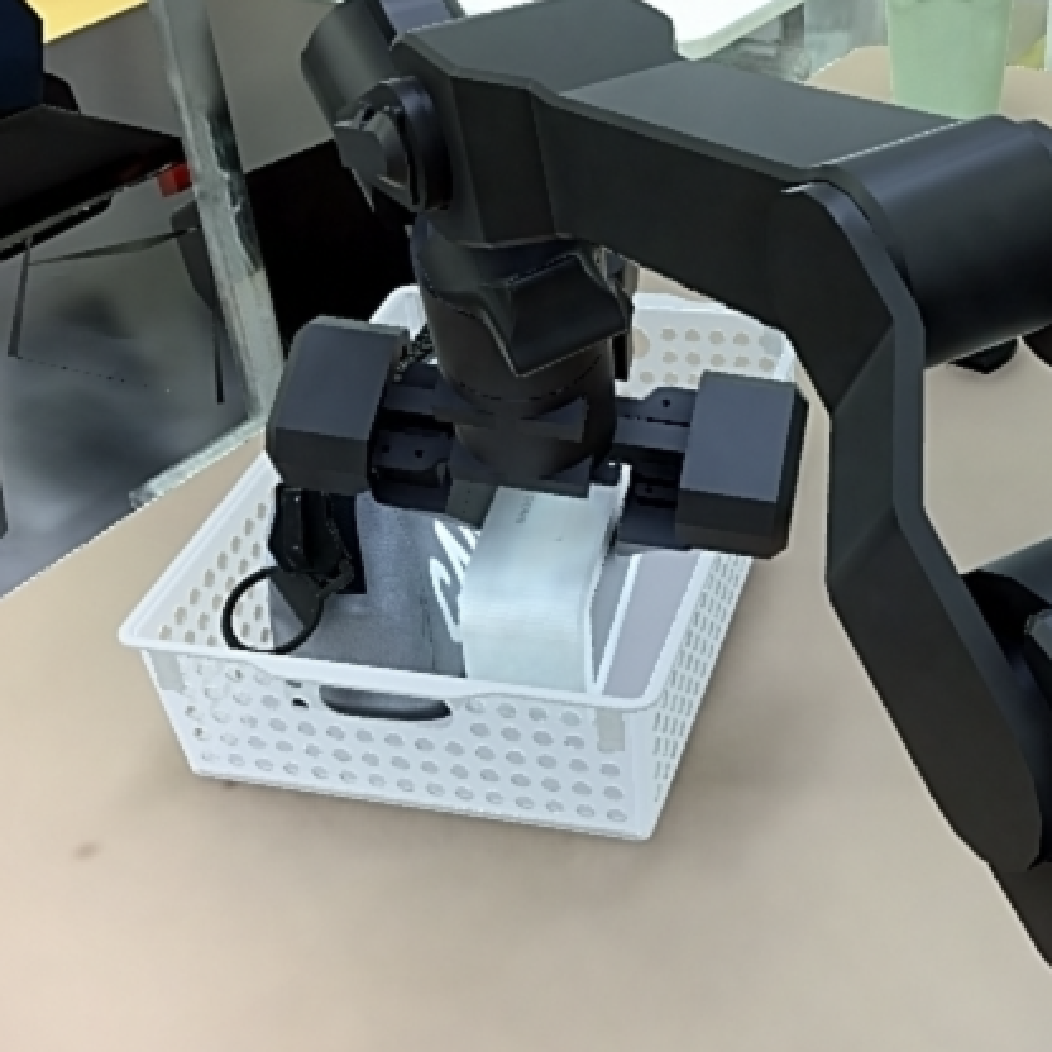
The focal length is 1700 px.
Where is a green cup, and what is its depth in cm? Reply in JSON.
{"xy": [962, 13], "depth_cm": 103.0}
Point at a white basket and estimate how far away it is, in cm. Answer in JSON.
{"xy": [238, 719], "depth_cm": 65.2}
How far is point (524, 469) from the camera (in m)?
0.57
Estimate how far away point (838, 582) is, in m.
0.29
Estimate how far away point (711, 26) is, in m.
1.39
